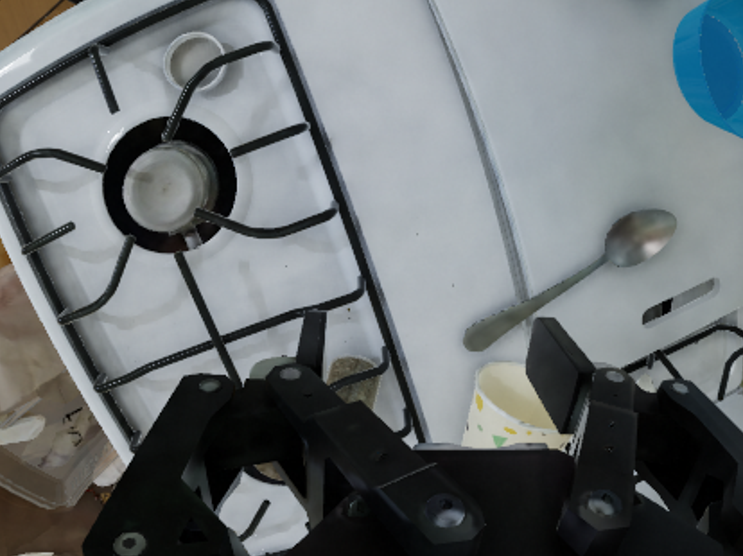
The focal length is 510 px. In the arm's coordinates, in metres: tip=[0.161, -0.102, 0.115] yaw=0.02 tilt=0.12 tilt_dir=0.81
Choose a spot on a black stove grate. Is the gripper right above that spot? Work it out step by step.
Black stove grate: at (305, 106)
Spot straight below the gripper: (359, 229)
Offset right in the picture ≈ -0.037 m
Offset up in the picture ≈ 0.084 m
Picture right, in the arm's axes = (cos(yaw), sin(yaw)) = (cos(0.02), sin(0.02)) = (1.000, 0.020)
Picture up, in the arm's axes = (-sin(yaw), cos(yaw)) = (-0.020, 1.000)
Move = offset right * picture right + offset up * picture up = -0.037 * (1.000, 0.020) + 0.084 * (-0.020, 1.000) = (-0.039, 0.083) m
Target = tip + move = (0.161, -0.102) + (-0.039, 0.083) = (0.122, -0.019) m
Distance to move = sqrt((-0.039)^2 + 0.083^2) = 0.092 m
Lined up (within 0.02 m)? 0.092 >= 0.02, so no
